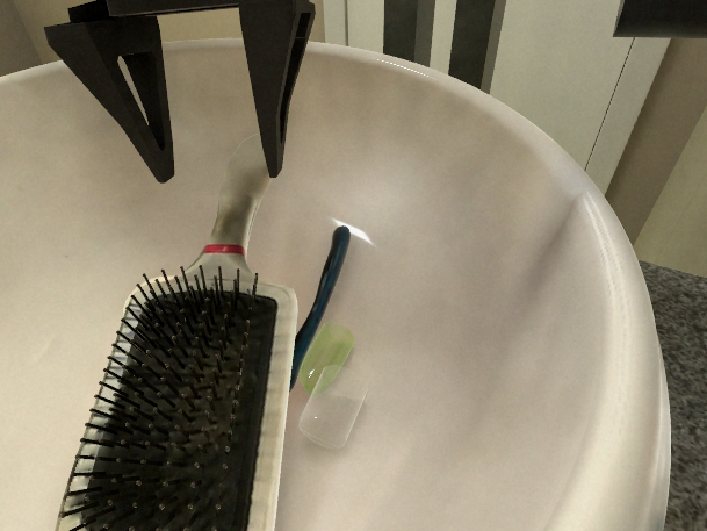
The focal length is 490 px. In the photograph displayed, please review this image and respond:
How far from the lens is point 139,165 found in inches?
12.88

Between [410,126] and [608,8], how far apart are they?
3.611ft

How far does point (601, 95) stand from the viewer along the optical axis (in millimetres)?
1245

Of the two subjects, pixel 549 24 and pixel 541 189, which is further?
pixel 549 24

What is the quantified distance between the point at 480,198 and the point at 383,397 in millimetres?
109

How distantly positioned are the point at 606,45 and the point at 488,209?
1.159m

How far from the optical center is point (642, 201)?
139.6 cm

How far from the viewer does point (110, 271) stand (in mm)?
301

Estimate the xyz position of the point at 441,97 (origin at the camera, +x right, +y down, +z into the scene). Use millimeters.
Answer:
(46, -89, 262)

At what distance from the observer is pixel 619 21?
226 millimetres

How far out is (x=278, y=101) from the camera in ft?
0.662

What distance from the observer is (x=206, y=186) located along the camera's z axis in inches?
13.23

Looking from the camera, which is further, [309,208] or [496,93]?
[496,93]

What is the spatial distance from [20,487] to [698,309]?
15.38 inches

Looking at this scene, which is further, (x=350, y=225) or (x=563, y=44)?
(x=563, y=44)

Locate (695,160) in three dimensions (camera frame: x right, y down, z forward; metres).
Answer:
(0.728, -0.224, 1.101)

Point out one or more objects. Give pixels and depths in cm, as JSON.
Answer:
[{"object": "white hairbrush", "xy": [210, 334], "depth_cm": 21.4}, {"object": "clear toothbrush cap", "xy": [332, 408], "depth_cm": 21.1}]

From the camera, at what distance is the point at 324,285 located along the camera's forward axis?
26.8 cm
